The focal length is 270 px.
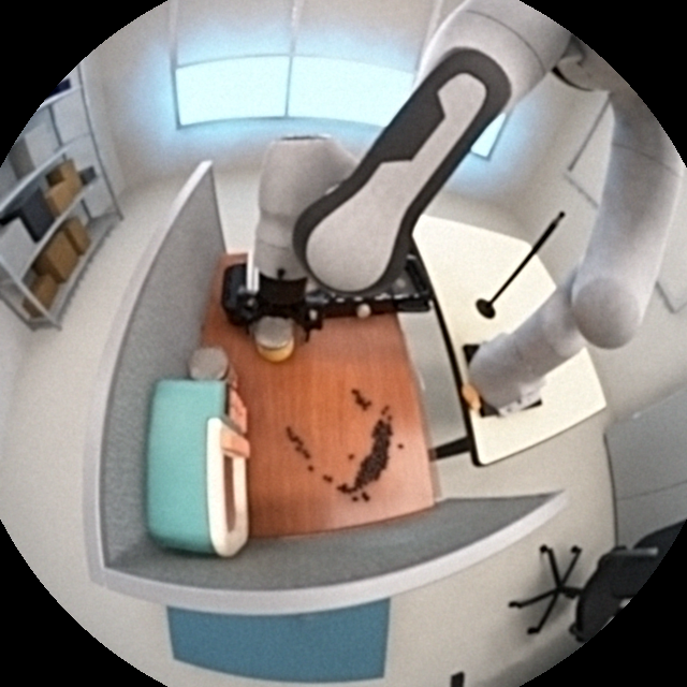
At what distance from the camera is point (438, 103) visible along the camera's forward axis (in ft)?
0.39

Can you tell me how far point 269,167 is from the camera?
22.8cm

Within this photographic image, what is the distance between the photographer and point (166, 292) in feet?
1.07

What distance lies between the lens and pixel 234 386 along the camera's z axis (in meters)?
0.44

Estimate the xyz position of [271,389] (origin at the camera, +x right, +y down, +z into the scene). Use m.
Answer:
(-0.130, 0.082, 0.460)

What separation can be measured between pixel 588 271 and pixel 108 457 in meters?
0.55

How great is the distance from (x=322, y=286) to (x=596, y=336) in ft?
1.03

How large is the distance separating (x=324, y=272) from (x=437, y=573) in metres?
0.27

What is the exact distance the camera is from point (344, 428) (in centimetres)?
44.5

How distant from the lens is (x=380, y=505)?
38.6 cm

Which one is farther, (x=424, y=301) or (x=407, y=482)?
(x=424, y=301)

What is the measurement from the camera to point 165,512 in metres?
0.21

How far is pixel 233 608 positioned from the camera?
119 mm

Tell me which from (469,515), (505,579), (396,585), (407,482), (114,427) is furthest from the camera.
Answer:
(505,579)

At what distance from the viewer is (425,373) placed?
1359 mm

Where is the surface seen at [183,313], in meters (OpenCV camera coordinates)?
(-0.270, -0.050, 0.390)

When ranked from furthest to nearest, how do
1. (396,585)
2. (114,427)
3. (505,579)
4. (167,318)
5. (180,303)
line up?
(505,579), (180,303), (167,318), (114,427), (396,585)

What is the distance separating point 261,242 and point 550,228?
21.40 inches

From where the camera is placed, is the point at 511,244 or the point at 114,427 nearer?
the point at 114,427

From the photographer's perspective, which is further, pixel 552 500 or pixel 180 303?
pixel 180 303

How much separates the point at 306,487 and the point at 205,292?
0.43m

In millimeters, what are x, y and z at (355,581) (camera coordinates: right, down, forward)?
(10, 185, 148)

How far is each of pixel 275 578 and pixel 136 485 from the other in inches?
7.20
